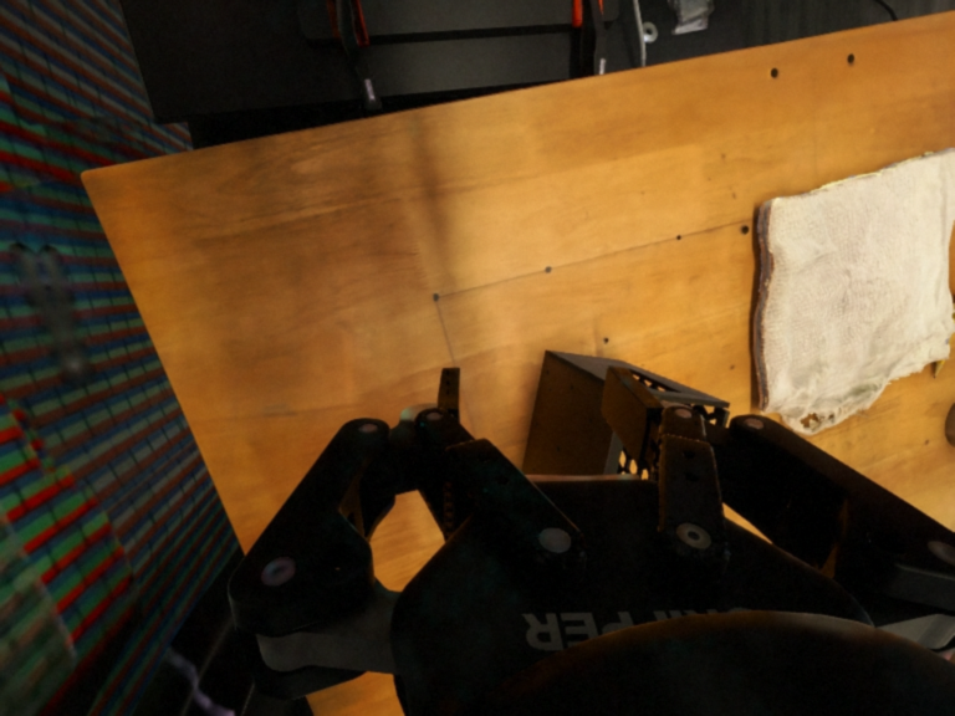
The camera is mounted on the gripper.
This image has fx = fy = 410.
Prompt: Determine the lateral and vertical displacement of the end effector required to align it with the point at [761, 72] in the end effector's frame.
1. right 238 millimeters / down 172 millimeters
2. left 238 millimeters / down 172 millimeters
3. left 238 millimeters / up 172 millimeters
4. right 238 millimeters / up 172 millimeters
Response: 4.

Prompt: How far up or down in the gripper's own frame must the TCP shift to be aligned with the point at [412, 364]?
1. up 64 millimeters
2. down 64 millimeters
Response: 2.

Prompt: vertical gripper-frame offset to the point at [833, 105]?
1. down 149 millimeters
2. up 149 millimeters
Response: 2.

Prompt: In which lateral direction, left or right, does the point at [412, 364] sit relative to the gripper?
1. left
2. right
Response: 1.

